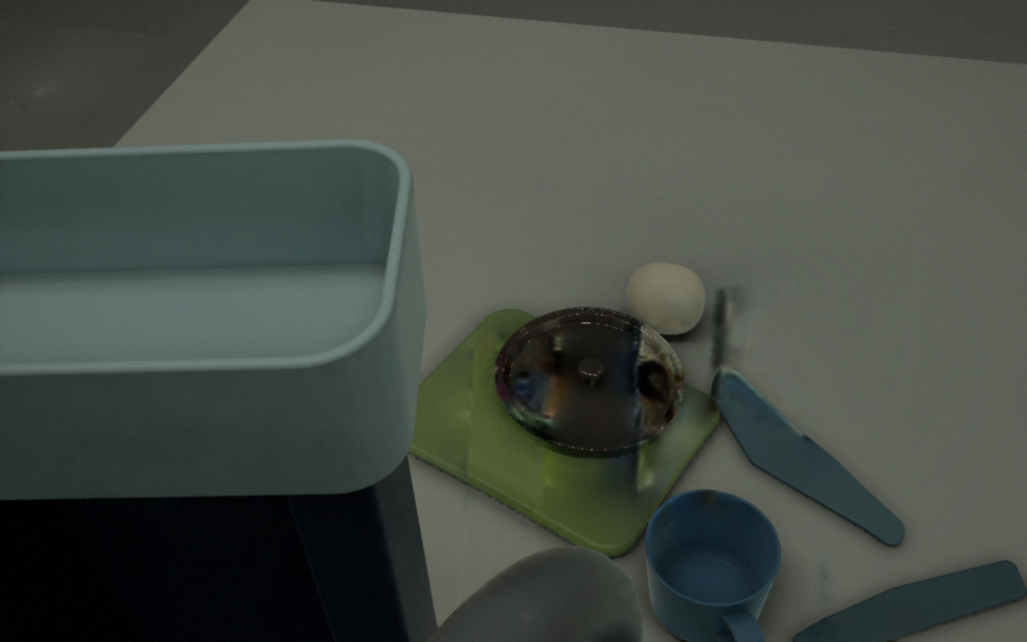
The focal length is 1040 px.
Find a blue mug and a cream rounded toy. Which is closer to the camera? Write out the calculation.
Blue mug: pixel (715, 558), depth: about 46.8 cm
Cream rounded toy: pixel (679, 294), depth: about 54.3 cm
Depths: 46.8 < 54.3
Answer: blue mug
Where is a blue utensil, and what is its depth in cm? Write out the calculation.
Location: (736, 399)
Endpoints: (711, 388), (888, 546)
Apparent span = sqrt((888 - 711)^2 + (546 - 388)^2) = 237 px
Physical span: about 11.6 cm
Depth = focal length * physical span / apparent span = 1040 * 11.6 / 237 = 50.9 cm
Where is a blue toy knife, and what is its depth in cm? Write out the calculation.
Location: (915, 604)
Endpoints: (900, 585), (915, 632)
Apparent span = sqrt((915 - 900)^2 + (632 - 585)^2) = 49 px
Physical span: about 2.1 cm
Depth = focal length * physical span / apparent span = 1040 * 2.1 / 49 = 44.6 cm
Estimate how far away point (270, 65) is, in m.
0.804
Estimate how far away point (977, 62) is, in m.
0.752
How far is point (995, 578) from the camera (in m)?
0.452
